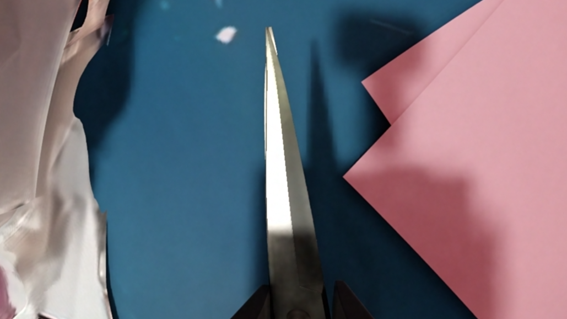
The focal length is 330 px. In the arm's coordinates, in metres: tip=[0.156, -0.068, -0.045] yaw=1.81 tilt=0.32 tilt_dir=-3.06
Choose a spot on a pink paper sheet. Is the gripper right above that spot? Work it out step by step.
Pink paper sheet: pixel (556, 166)
Where the gripper would land: (299, 253)
Offset right in the picture ≈ 0.149 m
Offset up in the picture ≈ 0.048 m
Picture right, in the arm's axes = (cos(yaw), sin(yaw)) = (cos(1.81), sin(1.81)) = (-0.237, 0.972)
Picture up, in the arm's axes = (-sin(yaw), cos(yaw)) = (-0.972, -0.237)
Move = offset right × picture right + offset up × picture up = 0.149 × (-0.237, 0.972) + 0.048 × (-0.972, -0.237) = (-0.082, 0.133) m
Target = tip + move = (0.156, -0.068) + (-0.082, 0.133) = (0.074, 0.065) m
Distance to move = √((-0.082)² + 0.133²) = 0.156 m
Lined up (within 0.02 m)? 0.156 ≥ 0.02, so no
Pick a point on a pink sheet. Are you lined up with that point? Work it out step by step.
Pink sheet: pixel (397, 86)
Where the gripper would land: (299, 253)
Offset right in the picture ≈ 0.045 m
Offset up in the picture ≈ 0.082 m
Picture right, in the arm's axes = (cos(yaw), sin(yaw)) = (cos(1.81), sin(1.81)) = (-0.237, 0.972)
Picture up, in the arm's axes = (-sin(yaw), cos(yaw)) = (-0.972, -0.237)
Move = offset right × picture right + offset up × picture up = 0.045 × (-0.237, 0.972) + 0.082 × (-0.972, -0.237) = (-0.090, 0.024) m
Target = tip + move = (0.156, -0.068) + (-0.090, 0.024) = (0.066, -0.044) m
Distance to move = √((-0.090)² + 0.024²) = 0.093 m
Lined up (within 0.02 m)? 0.093 ≥ 0.02, so no
